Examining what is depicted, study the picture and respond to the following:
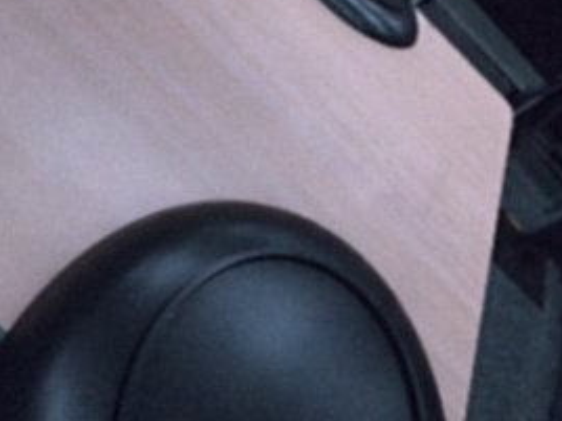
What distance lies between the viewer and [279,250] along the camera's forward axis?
0.651 ft

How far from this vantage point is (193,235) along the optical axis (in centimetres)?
19.1

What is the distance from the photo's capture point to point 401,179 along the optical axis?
32.6cm

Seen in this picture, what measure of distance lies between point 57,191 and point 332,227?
149 millimetres

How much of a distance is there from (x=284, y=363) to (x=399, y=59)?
37.3 cm

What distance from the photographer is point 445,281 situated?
29.4cm

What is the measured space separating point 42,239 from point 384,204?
8.29 inches

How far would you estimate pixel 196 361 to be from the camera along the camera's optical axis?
0.166m

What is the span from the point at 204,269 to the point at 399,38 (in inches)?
14.95

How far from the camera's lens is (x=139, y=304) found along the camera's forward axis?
16.7cm

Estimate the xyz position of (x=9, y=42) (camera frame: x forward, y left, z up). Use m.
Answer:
(0.212, 0.130, 0.087)

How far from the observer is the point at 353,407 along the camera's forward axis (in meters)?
0.188

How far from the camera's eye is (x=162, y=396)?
6.15 inches

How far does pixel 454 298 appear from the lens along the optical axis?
29.0 cm

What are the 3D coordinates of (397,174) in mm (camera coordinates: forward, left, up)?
(326, -101, 34)

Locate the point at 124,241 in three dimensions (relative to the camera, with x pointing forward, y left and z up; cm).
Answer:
(18.3, 6.1, -0.9)

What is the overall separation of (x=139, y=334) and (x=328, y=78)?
0.258m
